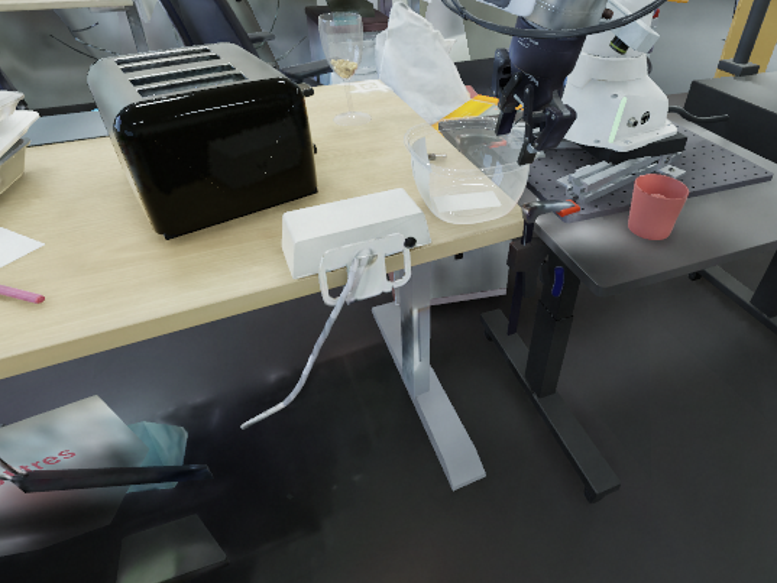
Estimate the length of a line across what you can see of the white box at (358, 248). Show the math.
Physical size ~ 18.8 cm
Edge pixels: (287, 264), (429, 234)
Size in the image = sqrt((429 - 287)**2 + (264 - 234)**2) = 145 px
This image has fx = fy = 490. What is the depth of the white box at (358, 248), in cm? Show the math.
Distance from the camera = focal length * physical size / size in the image = 490 * 18.8 / 145 = 63.5 cm
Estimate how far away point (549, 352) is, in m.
1.156
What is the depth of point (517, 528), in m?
1.090
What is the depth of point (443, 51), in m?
1.540
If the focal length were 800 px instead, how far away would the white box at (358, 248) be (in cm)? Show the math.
Distance from the camera = focal length * physical size / size in the image = 800 * 18.8 / 145 = 103.7 cm
